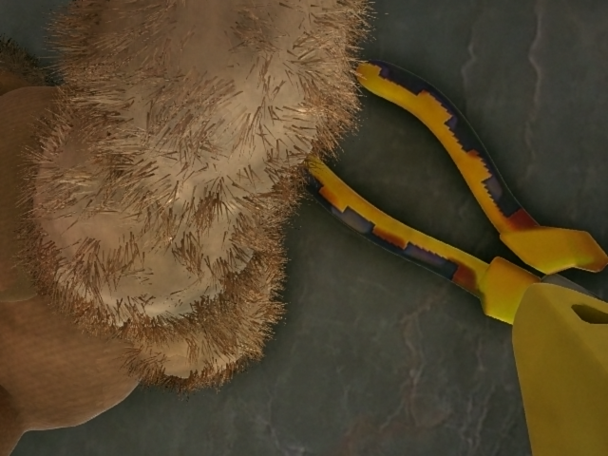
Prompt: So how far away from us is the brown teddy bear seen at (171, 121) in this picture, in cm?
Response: 10.7 cm

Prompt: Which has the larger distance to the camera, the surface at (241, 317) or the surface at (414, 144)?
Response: the surface at (414, 144)

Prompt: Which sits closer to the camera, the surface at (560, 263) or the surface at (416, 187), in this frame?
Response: the surface at (560, 263)

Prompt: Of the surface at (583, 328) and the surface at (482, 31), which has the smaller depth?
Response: the surface at (583, 328)

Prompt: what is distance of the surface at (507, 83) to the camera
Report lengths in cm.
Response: 21.2 cm

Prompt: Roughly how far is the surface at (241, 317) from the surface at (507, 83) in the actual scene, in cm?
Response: 11.7 cm

